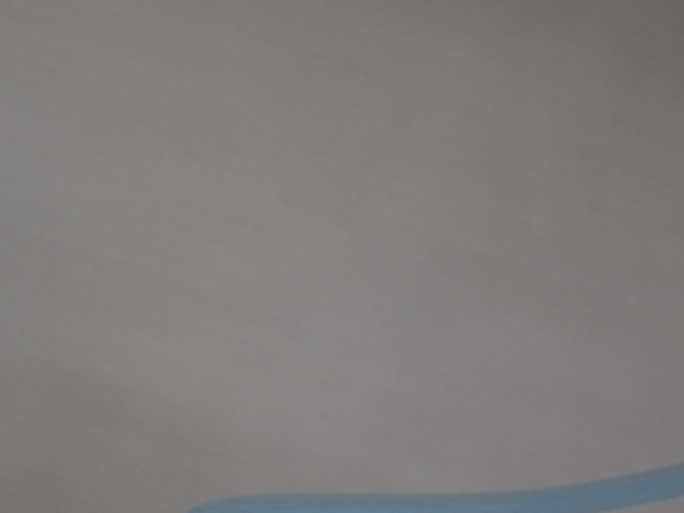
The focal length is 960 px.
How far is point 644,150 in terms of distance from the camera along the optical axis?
23.7 cm

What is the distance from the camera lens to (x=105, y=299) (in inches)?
8.63

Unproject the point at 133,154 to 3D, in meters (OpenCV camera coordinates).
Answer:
(-0.049, -0.024, 0.224)

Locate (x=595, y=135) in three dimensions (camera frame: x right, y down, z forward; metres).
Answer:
(0.060, -0.029, 0.236)

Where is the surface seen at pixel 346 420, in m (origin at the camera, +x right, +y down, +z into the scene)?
(0.001, 0.038, 0.222)

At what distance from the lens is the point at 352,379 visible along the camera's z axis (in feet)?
0.732

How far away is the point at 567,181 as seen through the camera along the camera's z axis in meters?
0.234

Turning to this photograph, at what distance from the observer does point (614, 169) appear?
0.773 ft

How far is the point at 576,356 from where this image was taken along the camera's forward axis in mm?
229

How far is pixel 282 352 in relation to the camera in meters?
0.222

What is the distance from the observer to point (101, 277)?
0.721ft

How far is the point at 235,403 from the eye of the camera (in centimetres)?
22.0
